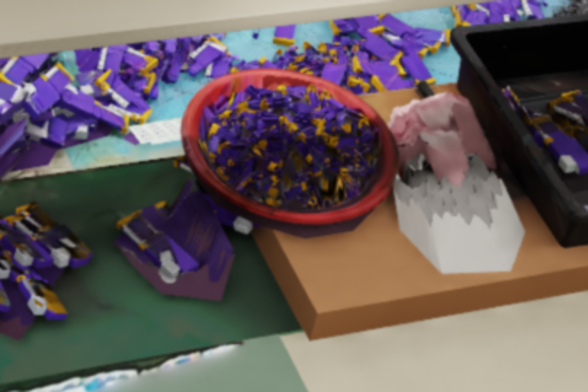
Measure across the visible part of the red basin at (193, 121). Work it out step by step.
Real size ~ 32.1 cm
Edge pixels: (184, 111), (393, 180)
Apparent size = sqrt((393 - 184)**2 + (180 - 111)**2) = 220 px
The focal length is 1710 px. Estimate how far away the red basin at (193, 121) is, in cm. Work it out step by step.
Depth = focal length * real size / apparent size = 1710 * 32.1 / 220 = 249.5 cm
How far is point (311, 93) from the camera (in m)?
2.581
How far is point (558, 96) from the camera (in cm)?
271.5
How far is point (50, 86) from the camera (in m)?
2.542
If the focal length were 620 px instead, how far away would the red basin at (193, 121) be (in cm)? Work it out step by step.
Depth = focal length * real size / apparent size = 620 * 32.1 / 220 = 90.5 cm
